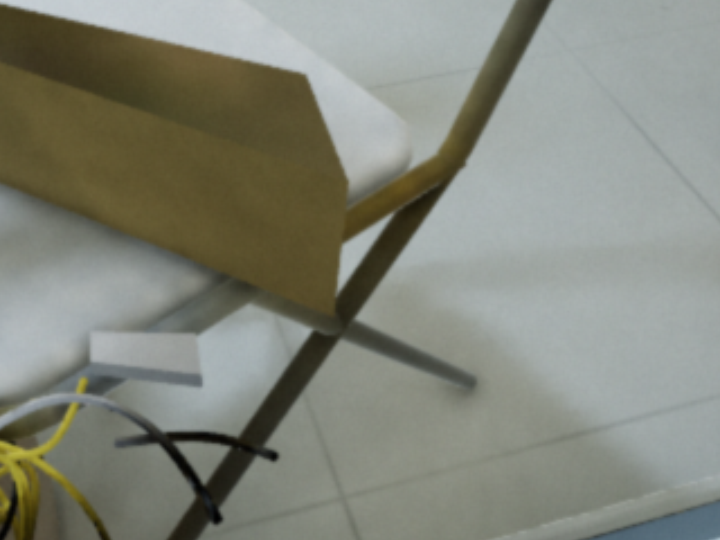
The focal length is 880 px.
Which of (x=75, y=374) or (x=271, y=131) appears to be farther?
(x=75, y=374)

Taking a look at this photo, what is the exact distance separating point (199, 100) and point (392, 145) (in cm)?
20.3

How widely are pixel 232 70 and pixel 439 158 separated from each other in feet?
0.68

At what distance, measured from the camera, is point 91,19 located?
2.219ft

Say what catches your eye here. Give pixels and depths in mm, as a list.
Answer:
- cardboard carton [237,181]: 452 mm

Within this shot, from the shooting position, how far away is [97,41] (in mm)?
472

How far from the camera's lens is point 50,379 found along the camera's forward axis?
485mm

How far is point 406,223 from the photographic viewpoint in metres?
0.64

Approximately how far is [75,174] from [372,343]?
1.007 feet

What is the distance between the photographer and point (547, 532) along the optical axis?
81.6cm

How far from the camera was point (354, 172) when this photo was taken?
599 mm

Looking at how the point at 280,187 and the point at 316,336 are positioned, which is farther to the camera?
the point at 316,336

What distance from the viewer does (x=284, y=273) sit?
1.641ft

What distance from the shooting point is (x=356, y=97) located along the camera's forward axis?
646 mm

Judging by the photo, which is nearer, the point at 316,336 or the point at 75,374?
the point at 75,374

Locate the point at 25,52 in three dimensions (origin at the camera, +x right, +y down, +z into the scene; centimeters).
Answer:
(-18.6, -12.1, 46.1)

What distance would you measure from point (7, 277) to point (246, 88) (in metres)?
0.19

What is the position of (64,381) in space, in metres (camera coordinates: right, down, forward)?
(-0.169, 0.064, 0.488)
